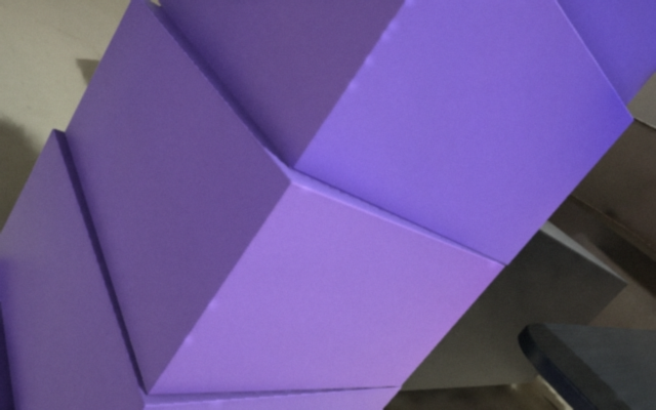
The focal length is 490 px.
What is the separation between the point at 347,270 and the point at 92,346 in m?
0.089

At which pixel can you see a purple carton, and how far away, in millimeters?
(192, 275), 138 millimeters

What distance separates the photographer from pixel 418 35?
0.396 ft

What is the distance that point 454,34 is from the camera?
0.126m

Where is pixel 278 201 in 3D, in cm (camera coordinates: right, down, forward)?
(-1.2, -0.1, 12.1)

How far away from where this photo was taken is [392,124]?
0.134m

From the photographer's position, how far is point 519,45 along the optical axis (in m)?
0.139

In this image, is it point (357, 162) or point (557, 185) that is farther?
point (557, 185)

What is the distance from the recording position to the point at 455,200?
0.167 meters

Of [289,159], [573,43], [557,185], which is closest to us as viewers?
[289,159]

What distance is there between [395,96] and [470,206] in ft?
0.206

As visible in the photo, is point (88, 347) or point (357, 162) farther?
point (88, 347)

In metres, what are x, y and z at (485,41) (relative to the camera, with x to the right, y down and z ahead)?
(0.042, -0.044, 0.132)

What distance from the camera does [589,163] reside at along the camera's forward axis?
19.5cm

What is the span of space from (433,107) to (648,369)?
0.444 m

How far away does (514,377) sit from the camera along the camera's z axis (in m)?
0.693

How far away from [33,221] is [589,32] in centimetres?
24.1

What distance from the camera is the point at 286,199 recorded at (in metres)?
0.122
